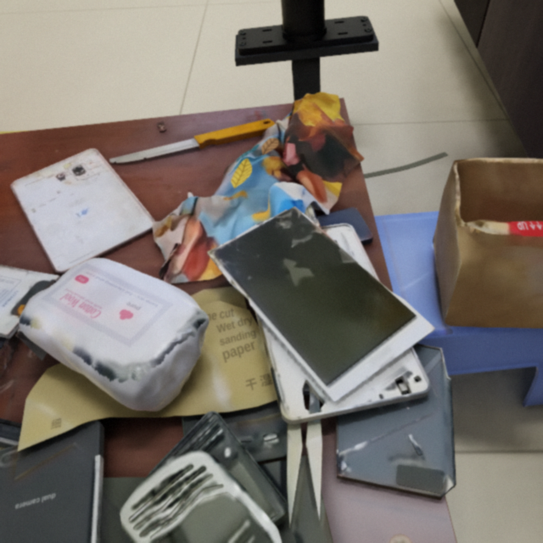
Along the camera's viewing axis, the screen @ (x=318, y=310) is 15.0 in out.
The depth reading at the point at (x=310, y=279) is 15.8 in.
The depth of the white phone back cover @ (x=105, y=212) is 20.5 in.
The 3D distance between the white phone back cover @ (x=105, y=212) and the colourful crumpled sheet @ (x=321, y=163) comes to 9.2 in.
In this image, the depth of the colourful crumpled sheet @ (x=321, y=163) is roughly 20.6 in.
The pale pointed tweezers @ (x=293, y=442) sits 12.8 in from the camera.
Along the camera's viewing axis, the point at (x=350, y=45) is 28.1 in out.
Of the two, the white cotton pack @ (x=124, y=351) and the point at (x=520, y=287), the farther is the point at (x=520, y=287).
